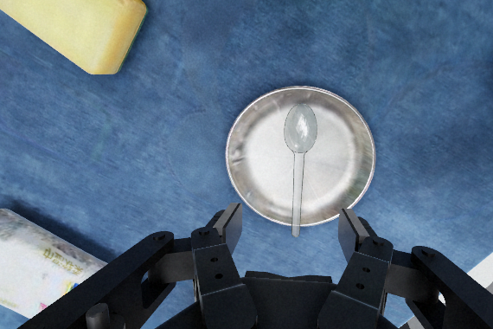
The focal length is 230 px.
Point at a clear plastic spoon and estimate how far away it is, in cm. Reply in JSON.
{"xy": [300, 122], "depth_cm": 21.4}
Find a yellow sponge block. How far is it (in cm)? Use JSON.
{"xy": [84, 1], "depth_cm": 16.8}
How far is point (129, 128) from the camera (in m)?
0.232
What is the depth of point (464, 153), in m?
0.215
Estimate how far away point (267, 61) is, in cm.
20.1
